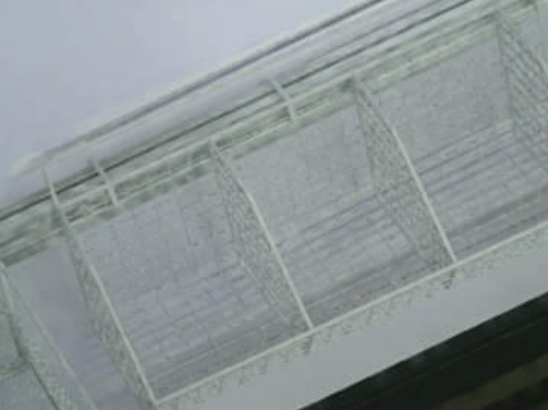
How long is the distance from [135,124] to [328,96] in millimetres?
149

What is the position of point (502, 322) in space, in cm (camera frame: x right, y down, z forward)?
(8.0, 4.1, 121.4)

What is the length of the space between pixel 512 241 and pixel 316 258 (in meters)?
0.17

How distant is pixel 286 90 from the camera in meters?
2.40

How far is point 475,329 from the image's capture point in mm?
1214

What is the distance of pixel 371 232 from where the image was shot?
2468 millimetres

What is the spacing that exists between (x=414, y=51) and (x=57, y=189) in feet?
0.88

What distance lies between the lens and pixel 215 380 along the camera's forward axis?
233.1 centimetres

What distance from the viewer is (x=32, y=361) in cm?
240.0

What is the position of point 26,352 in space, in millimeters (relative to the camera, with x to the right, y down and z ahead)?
(-171, 102, 2403)

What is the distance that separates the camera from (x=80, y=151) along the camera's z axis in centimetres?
234.4

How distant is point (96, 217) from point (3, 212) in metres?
0.06

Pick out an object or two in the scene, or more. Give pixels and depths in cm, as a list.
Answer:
- white wire rack (498, 17): 242.2 cm
- white mesh basket (43, 377): 237.6 cm

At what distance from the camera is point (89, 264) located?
7.588 feet

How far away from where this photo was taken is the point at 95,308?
240.4 cm
